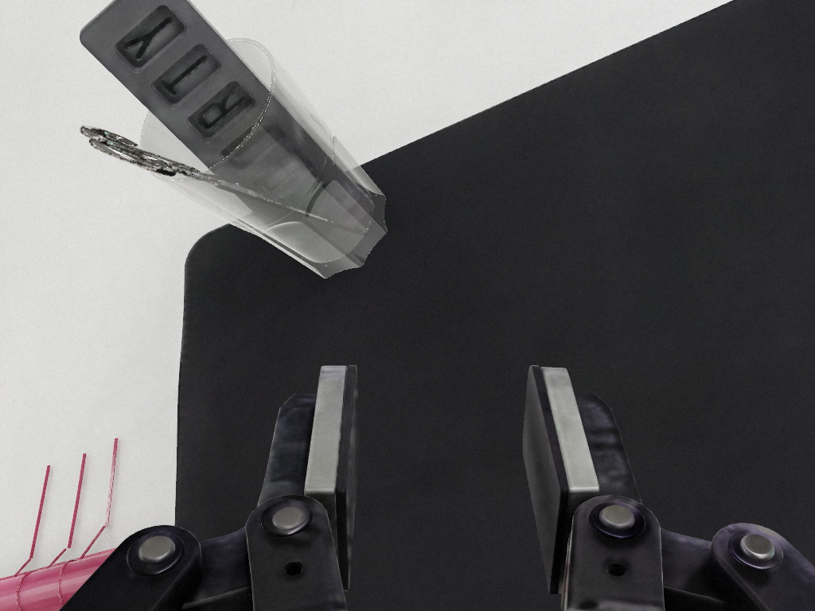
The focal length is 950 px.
By my estimate, the metal scissors @ <102, 144> are 40.1 cm from the camera.
To bring the tool in line with the metal scissors @ <102, 144>, nudge it left.
To reach point <348, 110>, the hand has to go left.
To line the gripper up with point <306, 309>, it needs to move 6.1 cm left.
Only counting the approach direction, point <644, 36> is forward of the fingertip plane by 33.7 cm.
Counting only the direction the gripper points, point <348, 110> is ahead of the jaw tips by 40.1 cm.
The gripper's remaining advance to be level with point <306, 309> is 29.4 cm.
In the left-right direction, point <644, 36> is displaced from the claw by 11.3 cm right.
